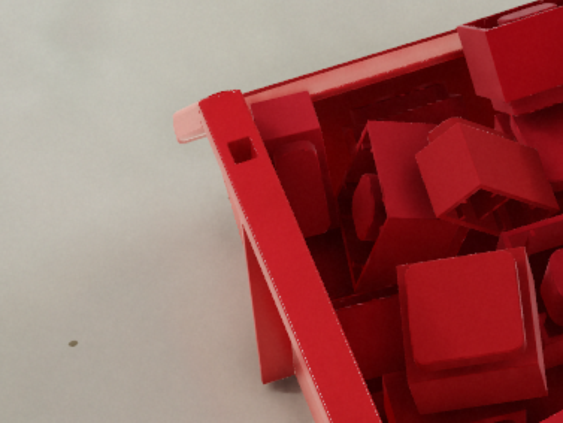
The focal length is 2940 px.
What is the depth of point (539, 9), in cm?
74.4
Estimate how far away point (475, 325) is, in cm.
68.3
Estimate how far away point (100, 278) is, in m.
0.775
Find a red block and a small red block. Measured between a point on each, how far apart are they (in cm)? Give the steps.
Red block: pixel (484, 317), depth ≈ 68.4 cm
Small red block: pixel (478, 174), depth ≈ 70.8 cm
Offset across the image ≈ 3.3 cm
Depth offset = 70.8 − 68.4 = 2.4 cm
Distance = √(offset across the image² + depth offset²) = √(3.3² + 2.4²) = 4.1 cm
